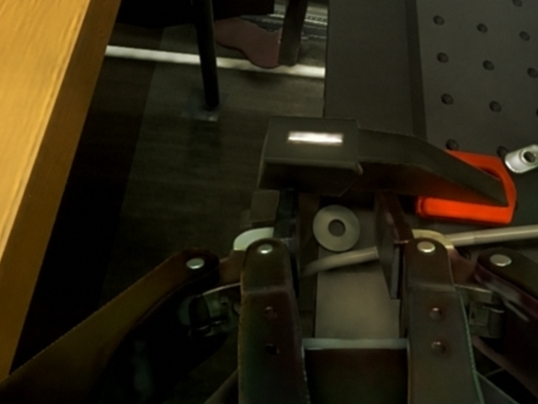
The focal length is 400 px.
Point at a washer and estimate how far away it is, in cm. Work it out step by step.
Position in the image: (339, 243)
Endpoints: (318, 210), (353, 246)
Span in the image = √((353 − 318)² + (246 − 210)²) = 50 px
True span ≈ 2.1 cm
Distance from the camera = focal length × true span / span in the image = 400 × 2.1 / 50 = 16.8 cm
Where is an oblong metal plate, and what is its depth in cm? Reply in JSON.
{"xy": [534, 150], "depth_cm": 18.9}
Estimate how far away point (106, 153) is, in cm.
103.1
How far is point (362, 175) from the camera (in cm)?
14.6
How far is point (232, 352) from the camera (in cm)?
89.7
